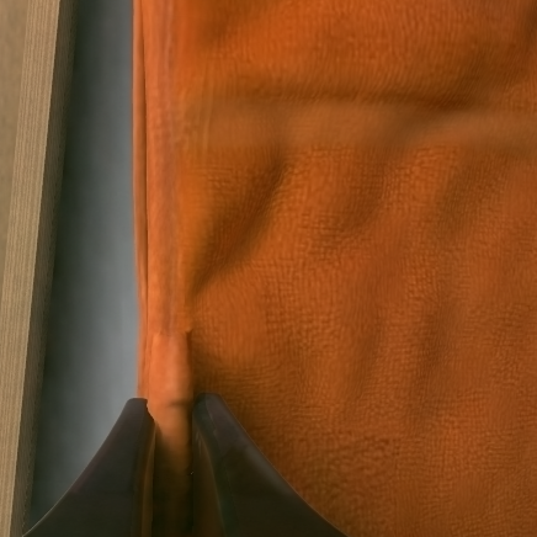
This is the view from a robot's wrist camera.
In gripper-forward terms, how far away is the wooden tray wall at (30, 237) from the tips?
4.8 cm
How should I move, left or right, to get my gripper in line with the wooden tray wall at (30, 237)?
left
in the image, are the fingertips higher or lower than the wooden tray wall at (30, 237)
lower
